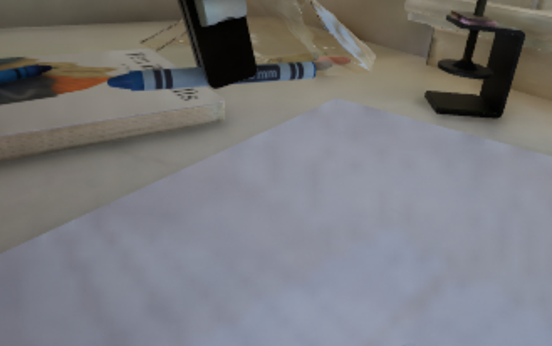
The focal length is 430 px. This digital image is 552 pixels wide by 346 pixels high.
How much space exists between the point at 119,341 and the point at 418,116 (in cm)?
26.4

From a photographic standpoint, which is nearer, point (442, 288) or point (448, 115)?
point (442, 288)

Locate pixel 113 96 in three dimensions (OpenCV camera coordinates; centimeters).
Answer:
(-10.5, -5.0, 29.0)

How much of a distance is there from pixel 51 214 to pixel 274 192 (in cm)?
9.8

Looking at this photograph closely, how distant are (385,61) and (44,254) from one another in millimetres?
407

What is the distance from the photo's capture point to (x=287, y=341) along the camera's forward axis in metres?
0.14

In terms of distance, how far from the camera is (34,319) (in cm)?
14.5

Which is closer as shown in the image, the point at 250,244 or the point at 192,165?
the point at 250,244

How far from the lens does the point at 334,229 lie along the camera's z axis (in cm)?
19.0

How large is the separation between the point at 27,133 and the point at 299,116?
163 mm

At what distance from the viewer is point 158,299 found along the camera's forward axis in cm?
15.3

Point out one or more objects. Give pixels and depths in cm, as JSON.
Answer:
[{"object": "blue crayon", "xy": [178, 81], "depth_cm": 18.0}, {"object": "black clamp", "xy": [495, 96], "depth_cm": 33.3}]

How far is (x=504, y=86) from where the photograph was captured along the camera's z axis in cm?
31.9

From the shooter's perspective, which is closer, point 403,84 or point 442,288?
point 442,288

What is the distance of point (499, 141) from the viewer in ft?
0.95

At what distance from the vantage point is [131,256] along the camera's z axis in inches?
6.78

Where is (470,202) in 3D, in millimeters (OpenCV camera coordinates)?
(100, 15, 212)

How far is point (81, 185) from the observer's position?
0.22 m
